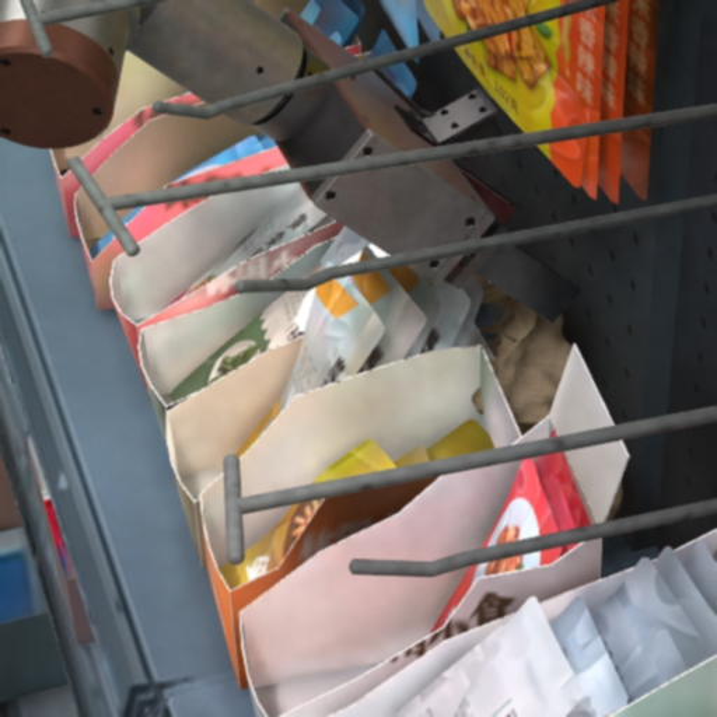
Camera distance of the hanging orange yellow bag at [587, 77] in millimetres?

912

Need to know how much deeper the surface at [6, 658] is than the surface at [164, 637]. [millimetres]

834

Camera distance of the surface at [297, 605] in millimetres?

1039

